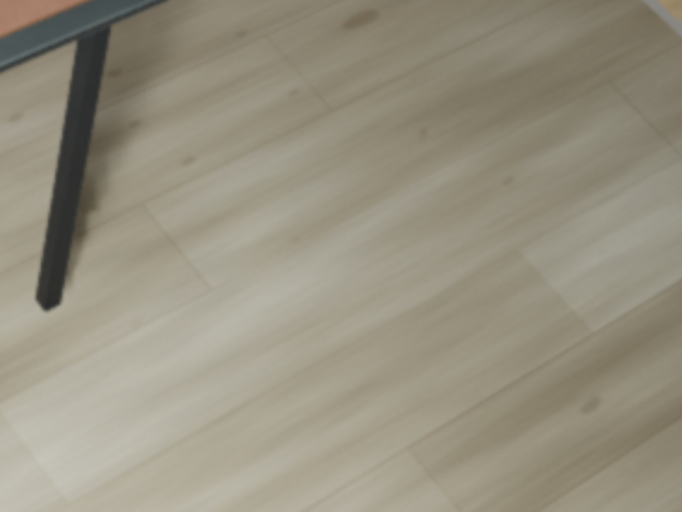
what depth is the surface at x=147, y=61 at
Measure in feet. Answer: 10.8
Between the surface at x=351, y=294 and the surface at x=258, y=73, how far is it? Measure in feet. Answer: 1.5
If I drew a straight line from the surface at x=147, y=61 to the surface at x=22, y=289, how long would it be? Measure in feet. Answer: 1.7
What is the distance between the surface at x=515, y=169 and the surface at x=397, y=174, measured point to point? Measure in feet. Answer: 0.7
